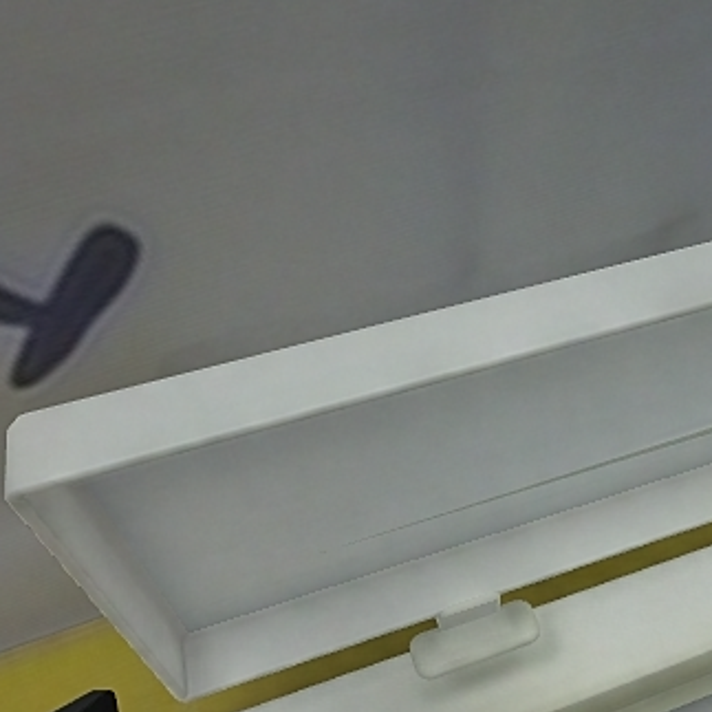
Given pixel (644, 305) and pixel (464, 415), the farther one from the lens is pixel (464, 415).
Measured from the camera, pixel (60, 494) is 10.9 centimeters away.
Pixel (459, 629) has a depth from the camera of 15.4 centimeters.
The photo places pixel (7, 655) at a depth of 24.4 centimeters.
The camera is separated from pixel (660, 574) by 15.8 centimeters.
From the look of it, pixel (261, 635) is 15.1 centimeters from the camera.
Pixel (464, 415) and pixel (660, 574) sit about 6.9 centimeters from each other.
